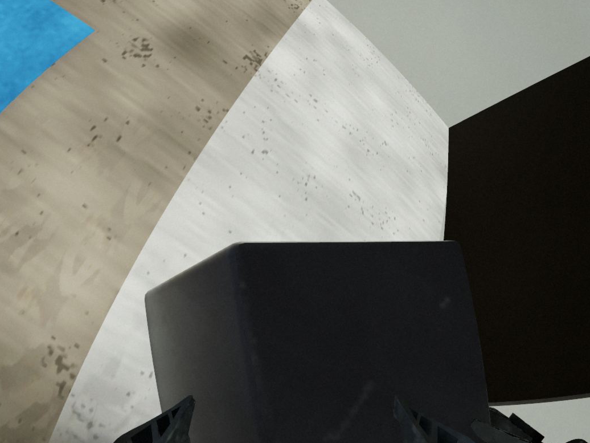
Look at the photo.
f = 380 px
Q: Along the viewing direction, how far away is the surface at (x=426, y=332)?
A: 20.0 cm
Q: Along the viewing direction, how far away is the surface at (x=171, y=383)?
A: 19.6 cm
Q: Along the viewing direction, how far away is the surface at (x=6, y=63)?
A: 20.3 cm
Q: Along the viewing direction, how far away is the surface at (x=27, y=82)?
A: 21.2 cm
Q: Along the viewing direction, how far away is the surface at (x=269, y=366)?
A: 13.4 cm
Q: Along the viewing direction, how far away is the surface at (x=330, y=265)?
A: 16.9 cm
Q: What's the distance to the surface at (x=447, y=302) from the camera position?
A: 22.4 cm
